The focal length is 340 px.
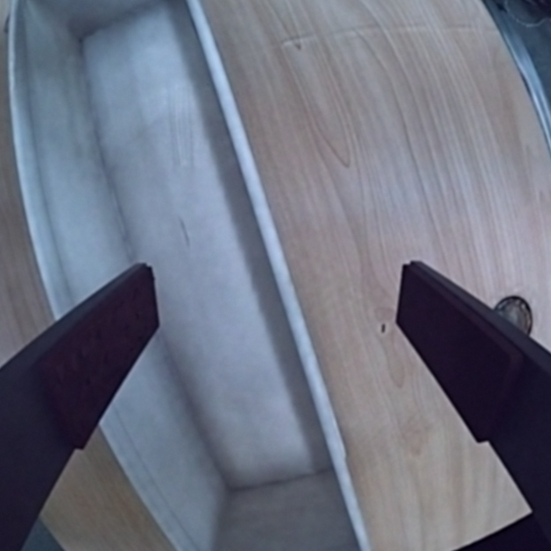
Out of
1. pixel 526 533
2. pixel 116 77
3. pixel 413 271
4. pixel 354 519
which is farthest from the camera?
pixel 526 533

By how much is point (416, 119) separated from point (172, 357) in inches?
9.51

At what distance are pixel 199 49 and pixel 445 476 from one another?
39.7cm

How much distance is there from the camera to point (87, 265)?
162 millimetres

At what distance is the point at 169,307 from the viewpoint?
217 mm

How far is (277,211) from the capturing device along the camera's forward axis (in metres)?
0.22

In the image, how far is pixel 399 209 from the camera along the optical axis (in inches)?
8.64

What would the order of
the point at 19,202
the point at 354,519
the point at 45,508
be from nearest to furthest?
the point at 354,519
the point at 19,202
the point at 45,508

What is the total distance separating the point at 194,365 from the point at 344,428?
0.12 m

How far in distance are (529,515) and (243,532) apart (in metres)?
1.57

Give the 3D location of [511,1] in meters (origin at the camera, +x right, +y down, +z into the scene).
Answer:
(0.872, -1.062, 0.764)

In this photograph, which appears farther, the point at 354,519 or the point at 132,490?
the point at 132,490

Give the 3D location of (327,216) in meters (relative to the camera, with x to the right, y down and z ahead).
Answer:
(0.034, -0.039, 0.221)

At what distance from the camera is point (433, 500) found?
0.24 meters

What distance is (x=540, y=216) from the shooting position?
0.707 feet

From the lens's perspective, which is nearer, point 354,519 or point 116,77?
point 354,519

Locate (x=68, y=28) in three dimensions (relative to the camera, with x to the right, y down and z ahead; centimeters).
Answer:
(-16.1, -19.6, 18.2)

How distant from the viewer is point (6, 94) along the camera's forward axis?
218 millimetres

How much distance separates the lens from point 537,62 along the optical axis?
2.580 ft

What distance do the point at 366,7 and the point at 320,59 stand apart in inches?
2.74

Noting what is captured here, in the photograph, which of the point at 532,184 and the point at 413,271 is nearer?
the point at 413,271

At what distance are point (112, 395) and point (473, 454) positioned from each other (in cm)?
29.9

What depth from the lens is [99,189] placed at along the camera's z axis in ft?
0.65
